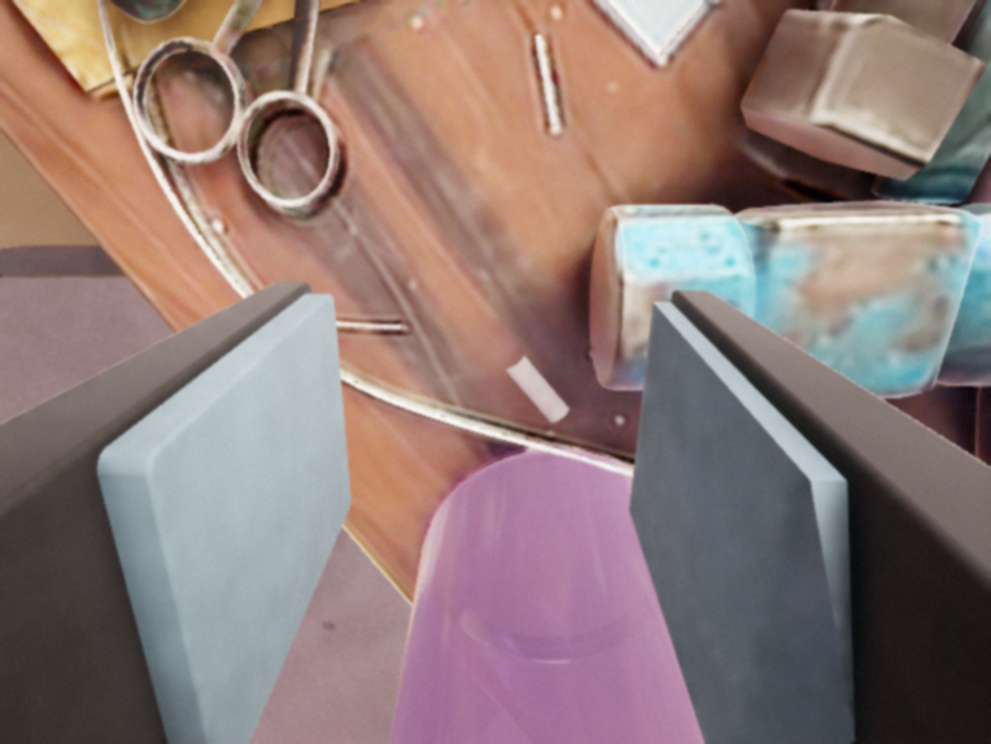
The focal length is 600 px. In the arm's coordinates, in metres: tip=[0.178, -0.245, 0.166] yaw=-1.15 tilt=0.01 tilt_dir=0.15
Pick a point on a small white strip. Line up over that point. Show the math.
Small white strip: at (531, 386)
Going straight down, the gripper lands at: (497, 272)
Gap right in the picture ≈ 0.010 m
Gap up in the picture ≈ -0.030 m
Picture right, in the arm's axes = (cos(yaw), sin(yaw)) = (cos(-1.15), sin(-1.15)) = (0.408, -0.913)
Picture up, in the arm's axes = (-sin(yaw), cos(yaw)) = (0.913, 0.408)
Move = gap right × picture right + gap up × picture up = 0.010 × (0.408, -0.913) + (-0.030) × (0.913, 0.408) = (-0.023, -0.021) m
Target = tip + move = (0.178, -0.245) + (-0.023, -0.021) = (0.155, -0.266) m
Distance to move = √((-0.023)² + (-0.021)²) = 0.031 m
Lined up before the move (within 0.02 m)? 0.031 ≥ 0.02, so no
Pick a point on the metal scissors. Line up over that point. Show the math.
Metal scissors: at (310, 8)
Going straight down, the gripper lands at: (497, 272)
Gap right in the picture ≈ -0.041 m
Gap up in the picture ≈ 0.057 m
Picture right, in the arm's axes = (cos(yaw), sin(yaw)) = (cos(-1.15), sin(-1.15)) = (0.408, -0.913)
Picture up, in the arm's axes = (-sin(yaw), cos(yaw)) = (0.913, 0.408)
Move = gap right × picture right + gap up × picture up = -0.041 × (0.408, -0.913) + 0.057 × (0.913, 0.408) = (0.035, 0.061) m
Target = tip + move = (0.178, -0.245) + (0.035, 0.061) = (0.213, -0.184) m
Distance to move = √(0.035² + 0.061²) = 0.070 m
Lined up before the move (within 0.02 m)? 0.070 ≥ 0.02, so no
